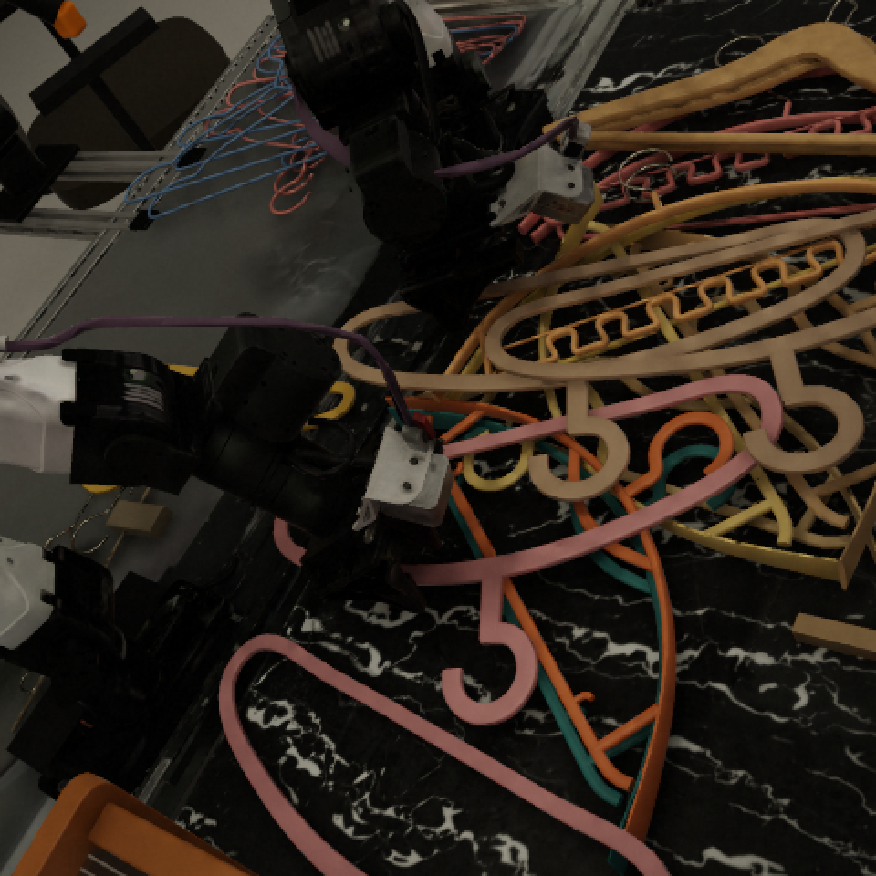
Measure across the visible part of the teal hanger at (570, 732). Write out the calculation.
Physical span ~ 10.0 cm
Opposite edges: (537, 679), (616, 806)
Apparent span = sqrt((616 - 537)**2 + (806 - 679)**2) = 150 px
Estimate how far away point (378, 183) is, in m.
0.741
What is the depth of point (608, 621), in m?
0.787
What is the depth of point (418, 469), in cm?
69.5
